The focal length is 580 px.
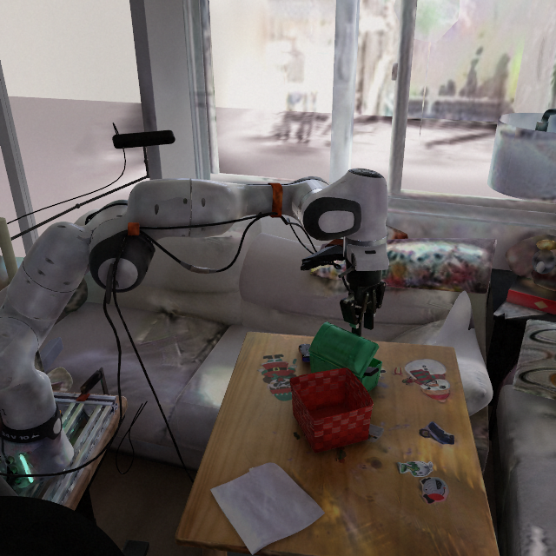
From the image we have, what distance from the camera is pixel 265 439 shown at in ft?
3.624

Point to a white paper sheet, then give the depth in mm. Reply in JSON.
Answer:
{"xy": [266, 500], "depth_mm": 972}

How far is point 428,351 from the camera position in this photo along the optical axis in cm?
135.9

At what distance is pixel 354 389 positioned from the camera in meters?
1.139

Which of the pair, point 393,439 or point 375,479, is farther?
point 393,439

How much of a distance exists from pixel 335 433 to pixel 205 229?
0.442 meters

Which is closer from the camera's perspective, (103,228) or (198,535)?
(198,535)

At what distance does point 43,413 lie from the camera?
4.067 feet

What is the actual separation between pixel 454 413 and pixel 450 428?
0.050 metres

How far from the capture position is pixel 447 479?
1.013m

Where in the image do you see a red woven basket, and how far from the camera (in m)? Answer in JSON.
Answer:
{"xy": [337, 423], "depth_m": 1.044}

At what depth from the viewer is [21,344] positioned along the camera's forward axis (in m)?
1.126

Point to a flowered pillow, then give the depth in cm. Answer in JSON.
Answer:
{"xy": [413, 264], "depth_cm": 228.0}

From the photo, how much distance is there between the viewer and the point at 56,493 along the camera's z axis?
1.271 metres

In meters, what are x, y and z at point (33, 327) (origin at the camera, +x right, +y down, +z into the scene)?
(-0.498, 0.102, 1.178)

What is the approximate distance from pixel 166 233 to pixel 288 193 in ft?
0.913

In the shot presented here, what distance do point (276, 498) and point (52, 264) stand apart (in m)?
0.571

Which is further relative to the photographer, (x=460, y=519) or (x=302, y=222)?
(x=302, y=222)

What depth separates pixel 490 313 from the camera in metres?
2.521

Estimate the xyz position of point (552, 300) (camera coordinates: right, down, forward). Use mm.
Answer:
(1073, 86, 2259)
